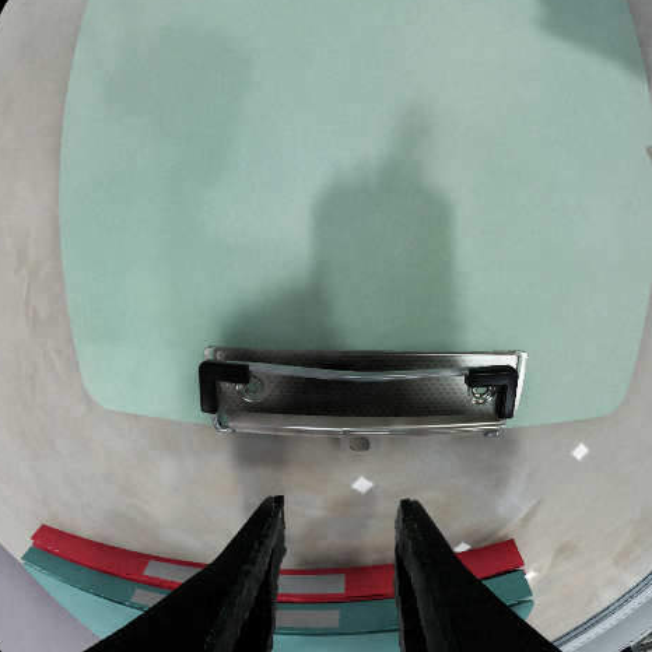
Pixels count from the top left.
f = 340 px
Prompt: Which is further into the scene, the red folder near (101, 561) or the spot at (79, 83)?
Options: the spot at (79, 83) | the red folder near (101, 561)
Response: the red folder near (101, 561)

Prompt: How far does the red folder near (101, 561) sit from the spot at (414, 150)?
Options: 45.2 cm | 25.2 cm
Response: 25.2 cm

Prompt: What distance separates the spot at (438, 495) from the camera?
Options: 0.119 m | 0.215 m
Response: 0.119 m

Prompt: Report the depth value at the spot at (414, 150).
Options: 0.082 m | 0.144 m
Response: 0.082 m

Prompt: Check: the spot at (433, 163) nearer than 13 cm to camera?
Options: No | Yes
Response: Yes

